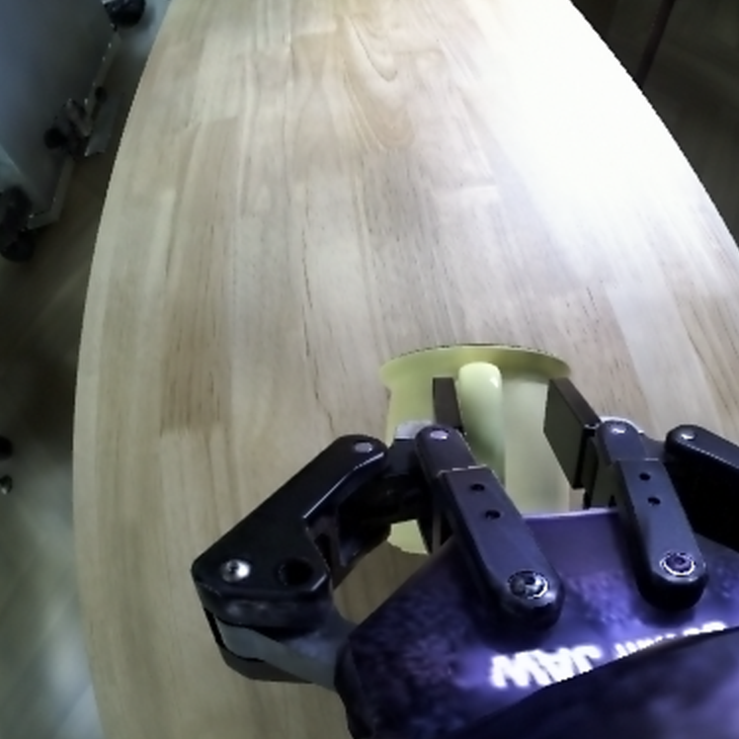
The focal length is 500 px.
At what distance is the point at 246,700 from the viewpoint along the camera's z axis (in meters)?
0.241

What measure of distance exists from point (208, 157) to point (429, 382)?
0.301m

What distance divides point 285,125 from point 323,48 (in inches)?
4.90

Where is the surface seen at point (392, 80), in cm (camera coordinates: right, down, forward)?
(1.5, -26.4, 40.8)

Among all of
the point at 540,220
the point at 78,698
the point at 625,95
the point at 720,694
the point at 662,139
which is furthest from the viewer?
the point at 78,698

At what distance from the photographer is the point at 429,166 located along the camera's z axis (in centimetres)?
36.3

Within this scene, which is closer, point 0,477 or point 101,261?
point 101,261

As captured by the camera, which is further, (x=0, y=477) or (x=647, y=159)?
(x=0, y=477)

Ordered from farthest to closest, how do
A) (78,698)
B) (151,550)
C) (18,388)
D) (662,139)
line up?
(18,388), (78,698), (662,139), (151,550)

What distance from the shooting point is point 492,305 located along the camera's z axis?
1.037 ft

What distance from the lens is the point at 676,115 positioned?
1.284m

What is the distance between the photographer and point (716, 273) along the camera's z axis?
1.018 ft

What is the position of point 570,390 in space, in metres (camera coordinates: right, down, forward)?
(0.063, 0.008, 0.150)

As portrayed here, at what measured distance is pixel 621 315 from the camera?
0.306 m

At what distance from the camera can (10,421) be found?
1.066 metres

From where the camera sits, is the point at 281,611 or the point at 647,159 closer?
the point at 281,611

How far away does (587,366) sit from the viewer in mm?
295

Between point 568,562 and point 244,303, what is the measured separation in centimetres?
28.9

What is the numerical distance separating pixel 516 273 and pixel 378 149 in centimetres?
15.4

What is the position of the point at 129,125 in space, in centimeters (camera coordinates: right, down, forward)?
(-24.4, -22.8, 41.7)

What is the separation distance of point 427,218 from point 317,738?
343 millimetres

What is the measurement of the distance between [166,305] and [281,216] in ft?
0.347

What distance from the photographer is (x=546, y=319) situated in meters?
0.309
